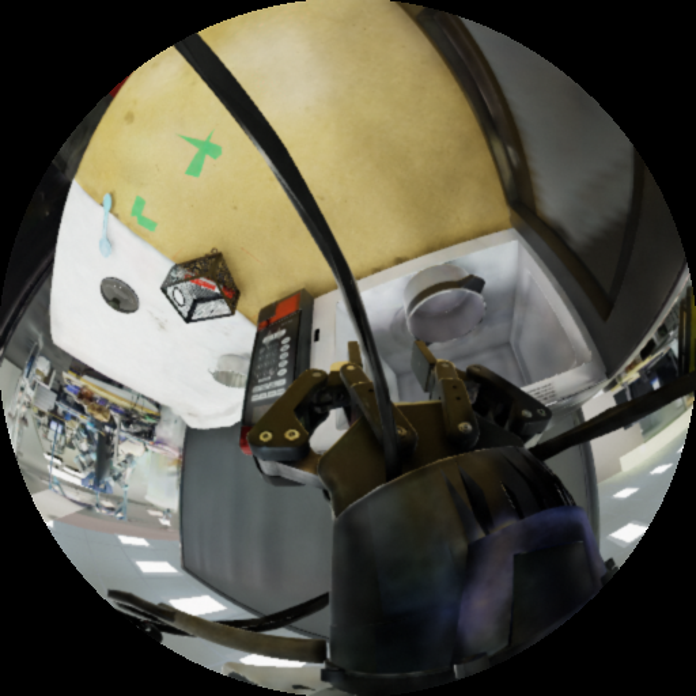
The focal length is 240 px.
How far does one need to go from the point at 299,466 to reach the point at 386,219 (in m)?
0.338

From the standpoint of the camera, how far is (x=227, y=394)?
0.874 meters

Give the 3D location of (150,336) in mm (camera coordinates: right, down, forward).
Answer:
(-560, -33, 522)

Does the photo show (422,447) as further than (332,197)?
No

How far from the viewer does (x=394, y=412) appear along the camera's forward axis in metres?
0.088

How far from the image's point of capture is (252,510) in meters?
0.753

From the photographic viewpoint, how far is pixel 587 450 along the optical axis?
1.222ft

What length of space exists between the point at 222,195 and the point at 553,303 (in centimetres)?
46.9

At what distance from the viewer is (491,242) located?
0.956ft

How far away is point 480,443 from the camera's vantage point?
0.077 metres

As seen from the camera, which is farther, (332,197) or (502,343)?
(502,343)

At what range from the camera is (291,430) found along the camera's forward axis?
0.277 feet

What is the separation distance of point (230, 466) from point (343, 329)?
3.026 feet

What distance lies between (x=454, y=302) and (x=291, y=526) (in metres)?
0.841

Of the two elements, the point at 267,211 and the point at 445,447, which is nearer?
the point at 445,447

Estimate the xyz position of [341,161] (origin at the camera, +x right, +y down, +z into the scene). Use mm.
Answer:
(-8, -233, 238)

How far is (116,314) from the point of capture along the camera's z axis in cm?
42.8
